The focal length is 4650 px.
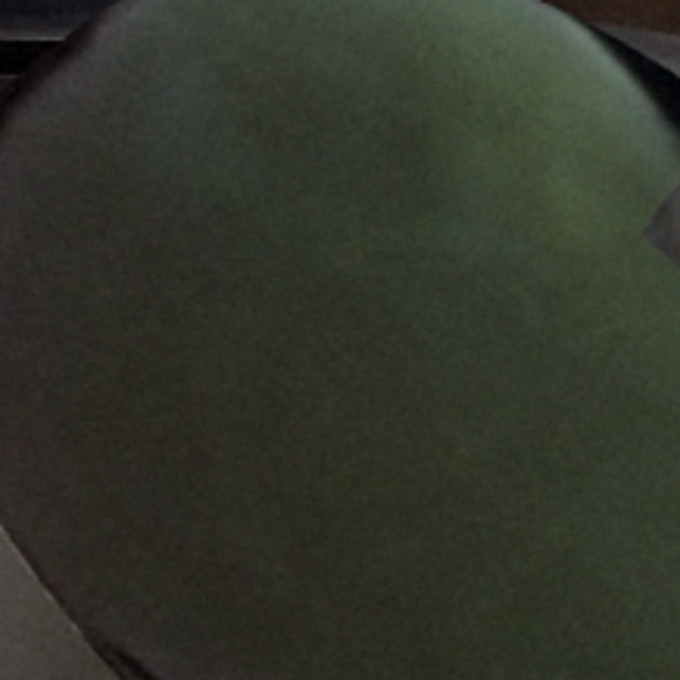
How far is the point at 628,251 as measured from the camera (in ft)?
1.957

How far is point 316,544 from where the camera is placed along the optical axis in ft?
1.904

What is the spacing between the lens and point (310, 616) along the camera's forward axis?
57.5 centimetres

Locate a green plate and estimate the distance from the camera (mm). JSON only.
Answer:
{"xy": [400, 403], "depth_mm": 590}

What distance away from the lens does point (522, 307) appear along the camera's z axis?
1.959 feet

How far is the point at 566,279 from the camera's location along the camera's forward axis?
23.56 inches

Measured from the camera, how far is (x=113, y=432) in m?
0.582

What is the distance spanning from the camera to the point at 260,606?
57.3cm

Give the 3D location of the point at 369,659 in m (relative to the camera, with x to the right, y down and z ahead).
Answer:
(0.004, 0.039, 0.572)

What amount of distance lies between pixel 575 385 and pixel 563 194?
2.6cm

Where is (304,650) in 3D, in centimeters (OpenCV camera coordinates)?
(-0.4, 3.8, 57.0)

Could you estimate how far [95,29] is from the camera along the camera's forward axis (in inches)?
23.67
